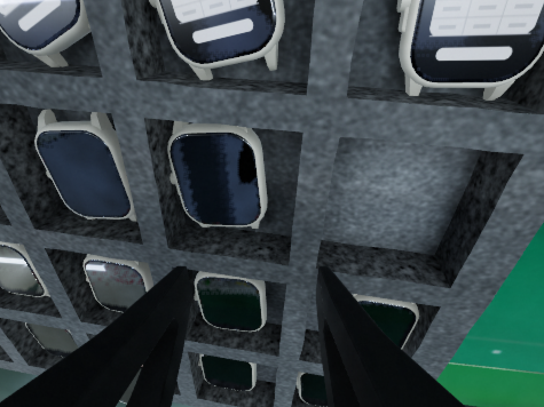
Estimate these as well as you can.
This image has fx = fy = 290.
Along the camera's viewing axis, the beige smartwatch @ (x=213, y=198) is 12.3 centimeters out.
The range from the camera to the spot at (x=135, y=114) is 9.9 centimeters.
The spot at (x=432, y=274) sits 12.6 centimeters from the camera.
